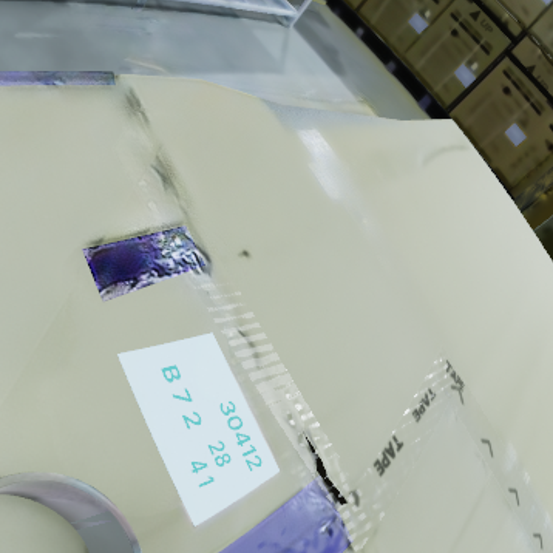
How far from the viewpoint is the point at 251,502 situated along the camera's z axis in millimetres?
295

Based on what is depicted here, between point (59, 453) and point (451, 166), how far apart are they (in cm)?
77.2

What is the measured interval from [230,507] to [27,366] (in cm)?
14.7

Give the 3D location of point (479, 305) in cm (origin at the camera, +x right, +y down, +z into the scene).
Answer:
(26.6, 4.6, 62.1)

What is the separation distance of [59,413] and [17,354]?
40mm

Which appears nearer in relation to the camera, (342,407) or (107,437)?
(107,437)

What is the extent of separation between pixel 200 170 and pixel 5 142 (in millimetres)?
167

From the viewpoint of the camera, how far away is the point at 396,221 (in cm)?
58.4

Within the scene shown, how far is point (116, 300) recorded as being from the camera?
0.303 m

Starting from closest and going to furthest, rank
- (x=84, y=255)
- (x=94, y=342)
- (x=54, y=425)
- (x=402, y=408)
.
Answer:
(x=54, y=425), (x=94, y=342), (x=84, y=255), (x=402, y=408)

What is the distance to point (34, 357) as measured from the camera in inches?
9.90

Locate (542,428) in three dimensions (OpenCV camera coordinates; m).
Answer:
(0.354, 0.213, 0.584)

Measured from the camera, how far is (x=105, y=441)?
257 mm

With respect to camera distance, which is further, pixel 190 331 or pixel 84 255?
pixel 190 331

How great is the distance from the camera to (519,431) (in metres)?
0.541

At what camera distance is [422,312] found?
522 millimetres

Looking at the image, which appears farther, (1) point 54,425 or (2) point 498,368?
(2) point 498,368

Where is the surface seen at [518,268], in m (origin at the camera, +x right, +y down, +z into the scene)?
(0.413, 0.002, 0.787)

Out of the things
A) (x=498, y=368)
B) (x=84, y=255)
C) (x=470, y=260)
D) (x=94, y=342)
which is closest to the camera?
(x=94, y=342)

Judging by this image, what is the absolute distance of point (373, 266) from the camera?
0.504 m

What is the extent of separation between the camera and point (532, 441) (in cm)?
55.1

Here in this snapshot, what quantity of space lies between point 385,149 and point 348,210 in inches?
7.78

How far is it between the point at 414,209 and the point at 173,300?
1.330 ft
